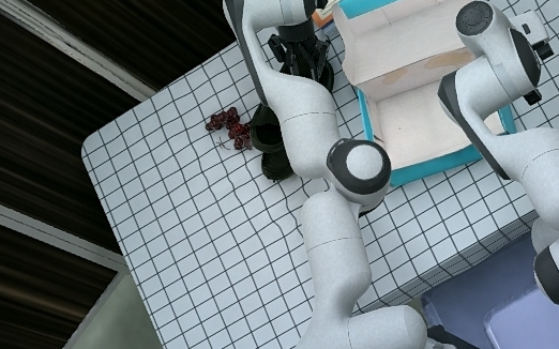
Question: How far back from the lens is the spot at (133, 153)? Give it in meters. Tell me briefly.
Answer: Roughly 3.91 metres.

Question: Quick sanity check: the spot at (335, 76) more than 9.3 metres out from the camera? Answer yes or no.
Answer: no

Question: How far is the spot at (43, 133) from where the picture was taken? Give it in meters. Tell me briefly.
Answer: Its depth is about 4.00 metres.

Question: What distance separates the spot at (214, 195) from the camera? Give it in meters. Tell me briefly.
Answer: Maybe 3.81 metres.

Question: For this image, determine the depth of the spot at (195, 238). Give it in meters. Tell me briefly.
Answer: I'd estimate 3.80 metres.

